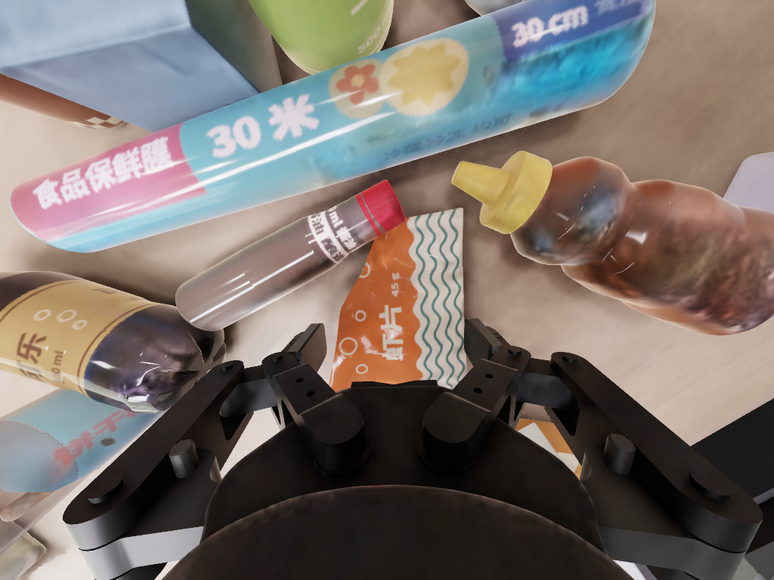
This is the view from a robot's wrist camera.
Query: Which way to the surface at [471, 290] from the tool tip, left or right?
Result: right
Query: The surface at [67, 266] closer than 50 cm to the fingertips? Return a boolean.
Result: true
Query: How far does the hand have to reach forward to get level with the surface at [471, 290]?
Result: 18 mm
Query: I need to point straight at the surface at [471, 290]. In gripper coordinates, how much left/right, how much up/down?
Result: 53 mm to the right; 23 mm up
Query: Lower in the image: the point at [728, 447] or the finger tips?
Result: the point at [728, 447]
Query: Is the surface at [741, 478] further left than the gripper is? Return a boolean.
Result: false
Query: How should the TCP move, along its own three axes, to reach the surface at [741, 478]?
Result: 319 mm to the right; 158 mm down; 34 mm forward
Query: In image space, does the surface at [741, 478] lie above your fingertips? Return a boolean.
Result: false
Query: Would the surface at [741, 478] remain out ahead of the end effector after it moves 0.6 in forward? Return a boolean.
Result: true
